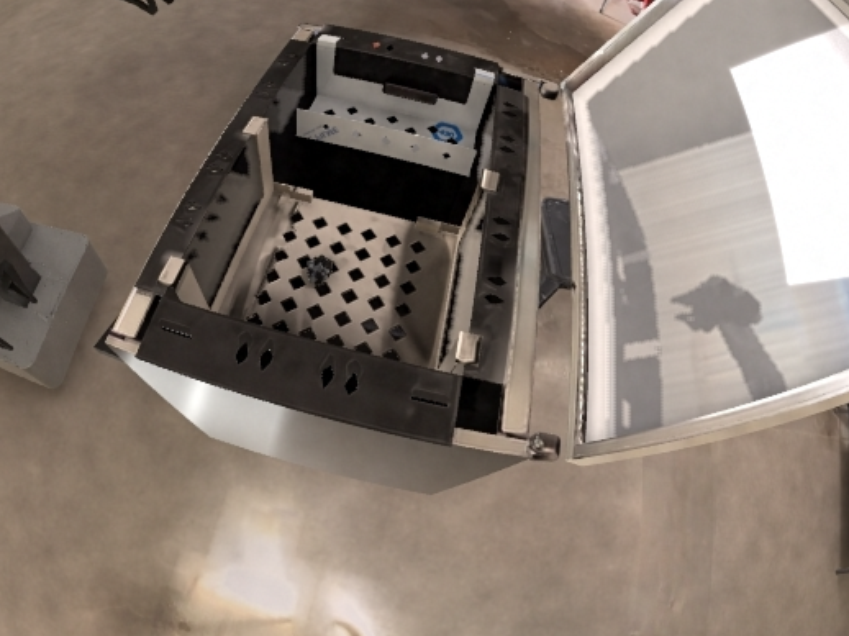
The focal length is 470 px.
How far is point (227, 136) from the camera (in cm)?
44.5
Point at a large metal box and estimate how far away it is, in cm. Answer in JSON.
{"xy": [741, 212], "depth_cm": 29.0}
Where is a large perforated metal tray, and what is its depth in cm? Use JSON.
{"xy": [256, 238], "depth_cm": 51.9}
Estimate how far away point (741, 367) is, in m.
0.246
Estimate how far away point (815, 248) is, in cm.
22.2
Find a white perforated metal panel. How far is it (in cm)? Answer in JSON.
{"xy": [430, 151], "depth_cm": 56.6}
